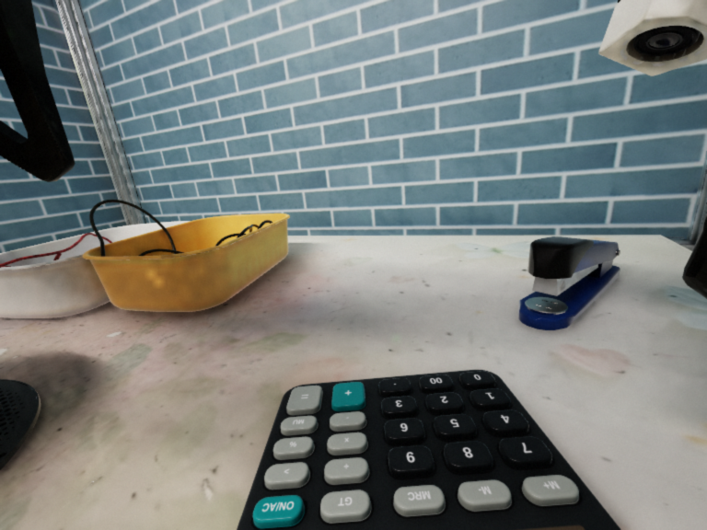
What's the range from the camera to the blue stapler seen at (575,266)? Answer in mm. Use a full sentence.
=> The blue stapler seen at (575,266) lies at roughly 233 mm from the camera.
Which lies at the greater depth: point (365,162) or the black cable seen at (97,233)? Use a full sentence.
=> In terms of distance to the camera, between point (365,162) and the black cable seen at (97,233) the larger belongs to point (365,162).
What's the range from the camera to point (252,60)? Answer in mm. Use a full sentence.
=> The distance from the camera to point (252,60) is 619 mm.
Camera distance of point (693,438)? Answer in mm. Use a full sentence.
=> The camera is separated from point (693,438) by 141 mm.
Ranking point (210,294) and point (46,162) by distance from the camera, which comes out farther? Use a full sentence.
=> Comparing how far point (210,294) and point (46,162) are from the camera, the farther is point (210,294).
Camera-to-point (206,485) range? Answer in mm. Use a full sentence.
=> The range from the camera to point (206,485) is 142 mm.
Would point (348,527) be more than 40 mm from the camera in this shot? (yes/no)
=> Yes
